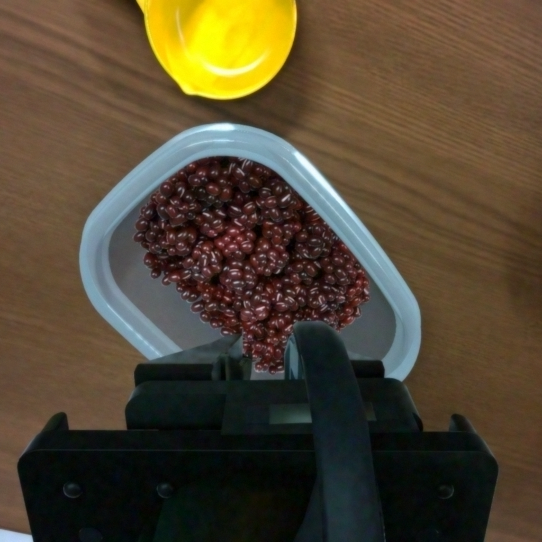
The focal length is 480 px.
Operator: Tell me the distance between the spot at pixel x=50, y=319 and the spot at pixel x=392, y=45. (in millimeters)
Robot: Approximately 262 mm.
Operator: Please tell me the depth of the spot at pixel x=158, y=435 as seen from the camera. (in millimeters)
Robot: It's 103 mm away.
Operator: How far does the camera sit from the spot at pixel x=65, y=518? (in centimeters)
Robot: About 10.5 cm.
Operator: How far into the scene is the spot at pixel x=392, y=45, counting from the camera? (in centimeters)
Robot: Somewhere near 23.5 cm.
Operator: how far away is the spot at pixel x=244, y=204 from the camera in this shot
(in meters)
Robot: Approximately 0.241 m.
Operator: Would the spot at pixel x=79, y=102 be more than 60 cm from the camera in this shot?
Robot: no
